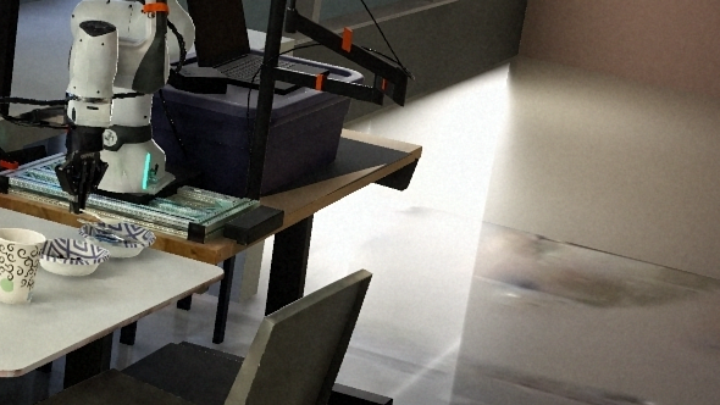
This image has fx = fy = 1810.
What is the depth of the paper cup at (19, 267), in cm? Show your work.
True size ≈ 13.5 cm
Endpoints: (19, 228), (19, 304)
Apparent size = 304 - 228 = 76 px
Depth = focal length * true size / apparent size = 1810 * 13.5 / 76 = 321.5 cm
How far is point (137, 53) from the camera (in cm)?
338.8
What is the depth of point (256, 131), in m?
3.854
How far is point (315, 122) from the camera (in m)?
4.188
